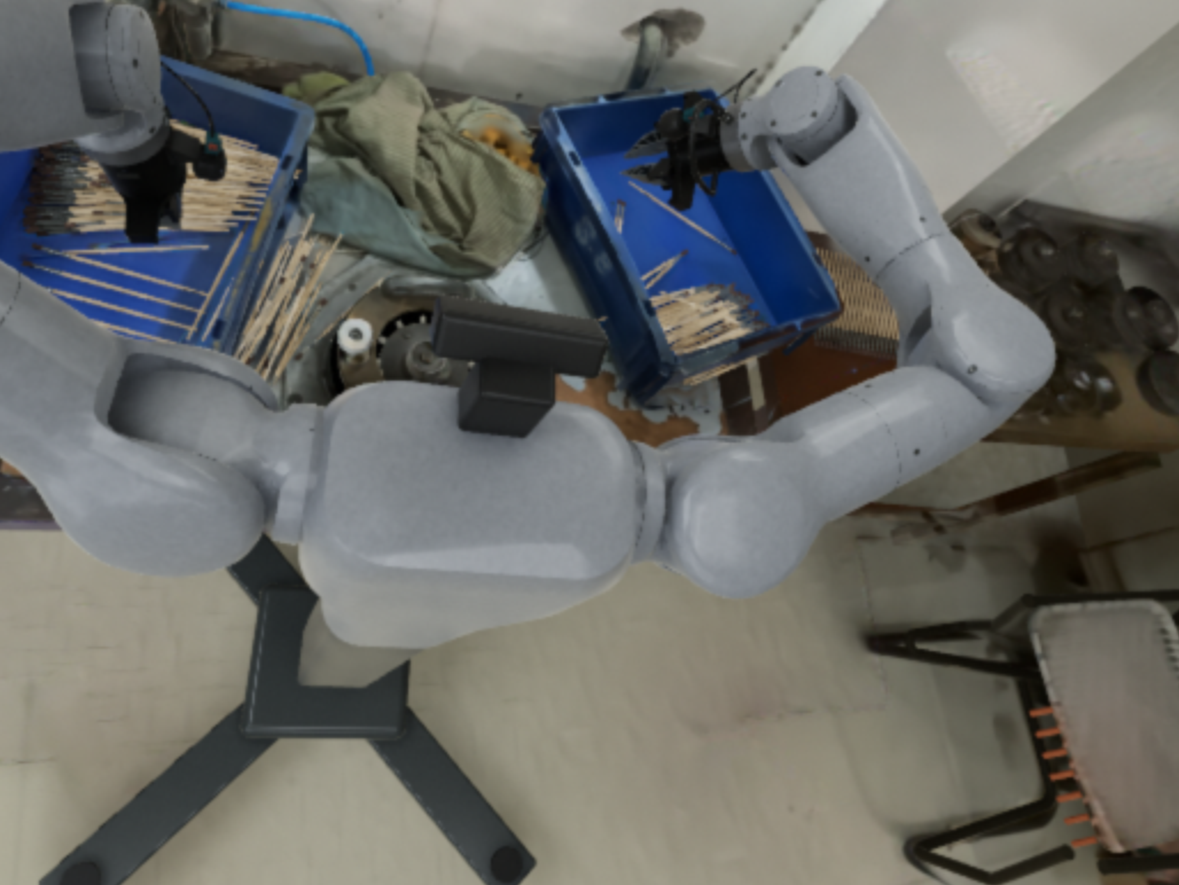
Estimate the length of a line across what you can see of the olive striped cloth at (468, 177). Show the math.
True size ~ 31.5 cm
Endpoints: (362, 82), (530, 233)
Apparent size = sqrt((530 - 362)**2 + (233 - 82)**2) = 226 px
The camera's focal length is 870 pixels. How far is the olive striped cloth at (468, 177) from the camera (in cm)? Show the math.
Distance = focal length * true size / apparent size = 870 * 31.5 / 226 = 121.3 cm
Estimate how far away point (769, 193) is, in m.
1.26
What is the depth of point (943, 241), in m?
0.80
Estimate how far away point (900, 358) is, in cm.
82.1
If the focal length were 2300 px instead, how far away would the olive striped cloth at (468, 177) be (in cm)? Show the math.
Distance = focal length * true size / apparent size = 2300 * 31.5 / 226 = 320.6 cm
